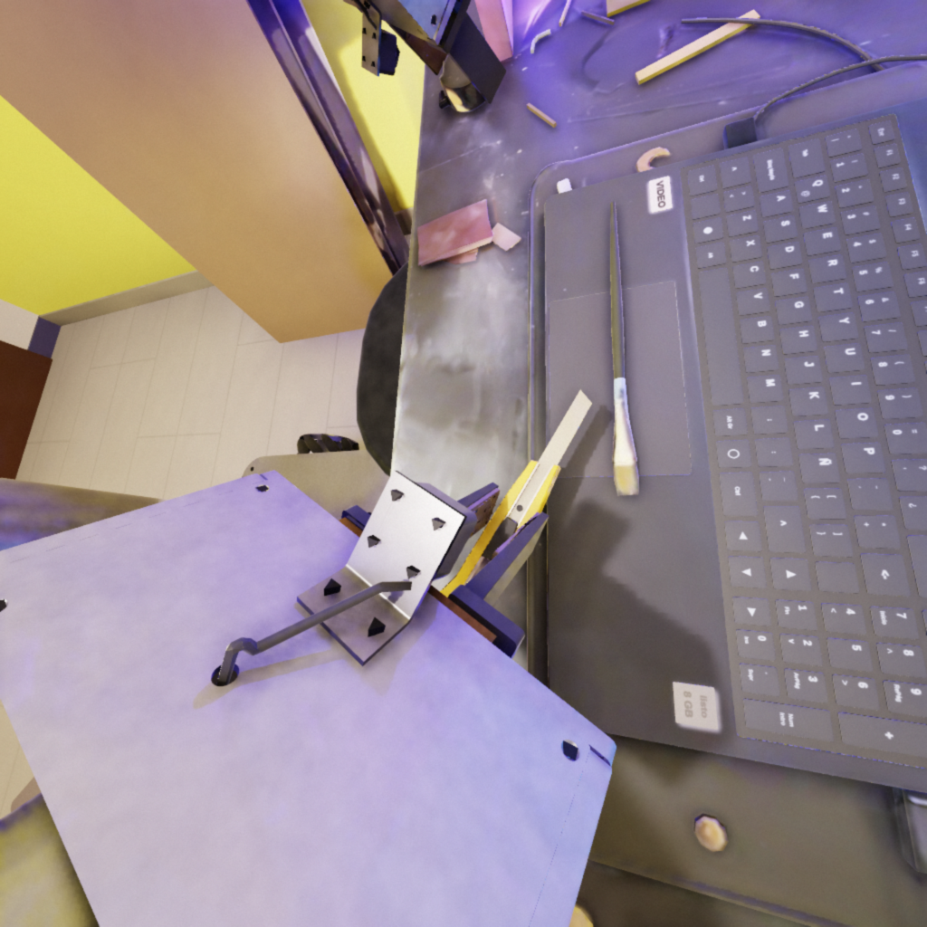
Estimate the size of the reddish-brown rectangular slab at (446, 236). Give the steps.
Physical size ≈ 7.0 cm
Edges: (418, 243), (490, 227)
Size in the image = √((490 − 418)² + (243 − 227)²) = 74 px
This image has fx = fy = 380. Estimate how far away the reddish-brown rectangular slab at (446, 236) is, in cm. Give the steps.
Distance = focal length × physical size ÷ size in the image = 380 × 7.0 ÷ 74 = 35.9 cm
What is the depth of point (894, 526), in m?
0.181
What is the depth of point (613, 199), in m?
0.268
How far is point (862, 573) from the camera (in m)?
0.182
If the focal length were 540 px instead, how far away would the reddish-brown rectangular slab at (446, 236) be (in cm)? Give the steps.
Distance = focal length × physical size ÷ size in the image = 540 × 7.0 ÷ 74 = 51.1 cm
